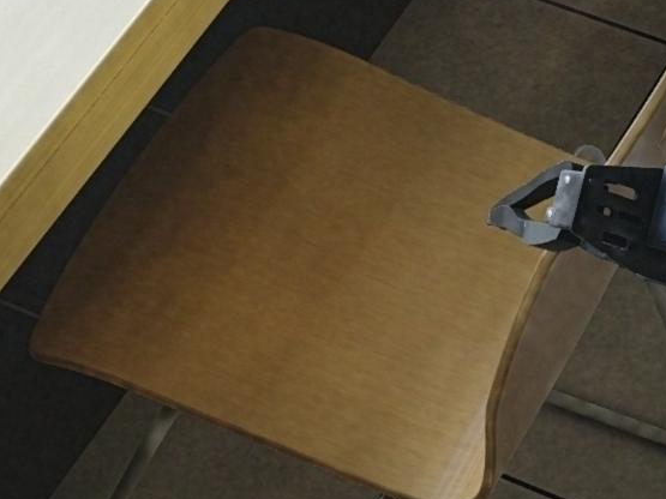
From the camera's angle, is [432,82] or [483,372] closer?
[483,372]

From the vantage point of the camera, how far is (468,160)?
2.30 m

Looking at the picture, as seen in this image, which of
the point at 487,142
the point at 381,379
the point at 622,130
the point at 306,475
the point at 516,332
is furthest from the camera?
the point at 622,130

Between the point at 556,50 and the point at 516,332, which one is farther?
the point at 556,50

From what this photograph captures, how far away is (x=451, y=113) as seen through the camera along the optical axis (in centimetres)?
232.6

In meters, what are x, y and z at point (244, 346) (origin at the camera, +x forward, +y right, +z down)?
(2.169, -0.071, 0.077)

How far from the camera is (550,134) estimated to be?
9.515ft

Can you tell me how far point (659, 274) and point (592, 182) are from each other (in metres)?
0.08

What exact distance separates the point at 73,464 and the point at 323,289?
0.53 metres

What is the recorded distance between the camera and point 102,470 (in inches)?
104.07

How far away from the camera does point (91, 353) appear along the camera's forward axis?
7.072ft

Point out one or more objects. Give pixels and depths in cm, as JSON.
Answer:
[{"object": "wooden chair", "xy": [331, 216], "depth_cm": 225.4}]

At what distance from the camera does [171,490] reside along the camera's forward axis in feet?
8.61

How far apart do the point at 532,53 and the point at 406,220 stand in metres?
0.76

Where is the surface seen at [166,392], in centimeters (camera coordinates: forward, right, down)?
(213.3, -13.0, 11.2)

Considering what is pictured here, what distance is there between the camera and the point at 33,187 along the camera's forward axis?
1.95m

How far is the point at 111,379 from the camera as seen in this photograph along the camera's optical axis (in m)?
2.14

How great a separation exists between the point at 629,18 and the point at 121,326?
40.11 inches
